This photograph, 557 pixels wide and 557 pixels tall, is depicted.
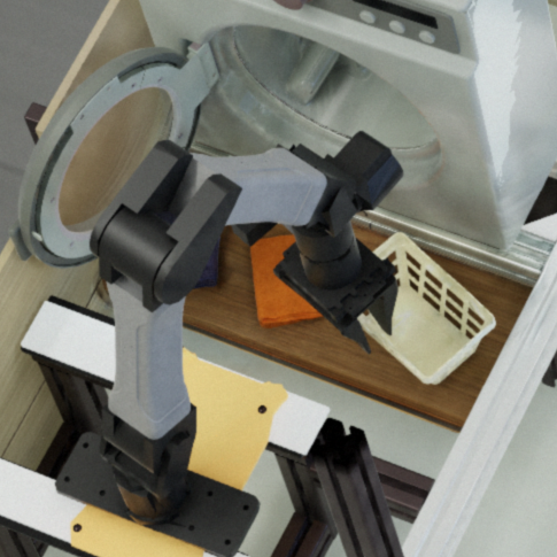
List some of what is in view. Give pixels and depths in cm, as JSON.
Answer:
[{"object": "cream plastic basket", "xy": [422, 338], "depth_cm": 451.7}]

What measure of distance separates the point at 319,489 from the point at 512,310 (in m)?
0.27

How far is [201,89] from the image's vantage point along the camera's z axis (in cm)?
447.5

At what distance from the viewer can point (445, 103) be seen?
14.042ft

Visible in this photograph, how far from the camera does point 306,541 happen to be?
4.53m

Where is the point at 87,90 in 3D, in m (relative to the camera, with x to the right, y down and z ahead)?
(-0.186, -0.183, 4.323)

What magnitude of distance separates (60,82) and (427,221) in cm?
133.6

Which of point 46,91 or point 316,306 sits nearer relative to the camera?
point 316,306

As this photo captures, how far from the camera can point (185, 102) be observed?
4465 millimetres

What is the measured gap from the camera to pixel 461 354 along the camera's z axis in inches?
174.62

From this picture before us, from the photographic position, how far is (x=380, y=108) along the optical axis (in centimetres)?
454.2

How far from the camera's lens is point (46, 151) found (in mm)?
4319

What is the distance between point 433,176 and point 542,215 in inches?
7.16

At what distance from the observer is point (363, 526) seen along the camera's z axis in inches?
162.78

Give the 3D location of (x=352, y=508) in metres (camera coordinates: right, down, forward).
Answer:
(0.068, 0.212, 4.107)

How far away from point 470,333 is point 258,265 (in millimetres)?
235

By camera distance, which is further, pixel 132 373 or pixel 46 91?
pixel 46 91
